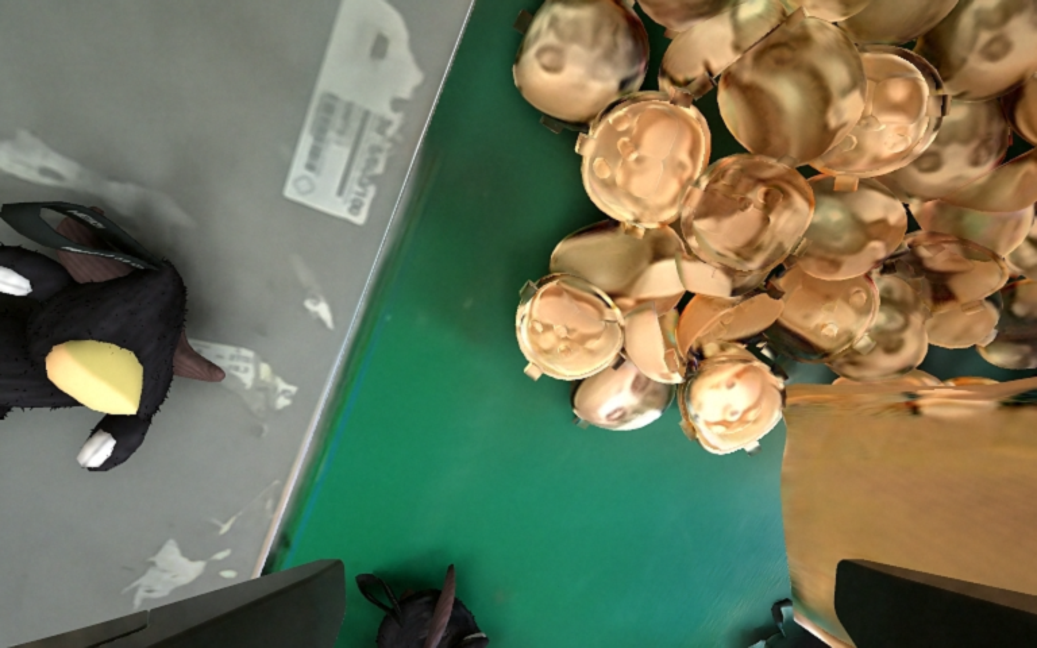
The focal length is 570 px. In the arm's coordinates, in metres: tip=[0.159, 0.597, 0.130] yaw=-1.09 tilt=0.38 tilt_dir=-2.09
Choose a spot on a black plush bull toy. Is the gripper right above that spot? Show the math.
Black plush bull toy: pixel (133, 328)
Going straight down, the gripper lands at: (461, 253)
Error right in the image ≈ -0.117 m
Error up in the image ≈ 0.001 m
Image right, in the arm's axes = (cos(yaw), sin(yaw)) = (cos(-1.09), sin(-1.09)) = (0.462, -0.887)
Image up, in the arm's axes = (-sin(yaw), cos(yaw)) = (0.887, 0.462)
Move = error right × image right + error up × image up = -0.117 × (0.462, -0.887) + 0.001 × (0.887, 0.462) = (-0.053, 0.104) m
New position = tip + move = (0.159, 0.597) + (-0.053, 0.104) = (0.106, 0.701) m
Length of the move = √((-0.053)² + 0.104²) = 0.117 m
Lined up (within 0.02 m)? 0.117 ≥ 0.02, so no
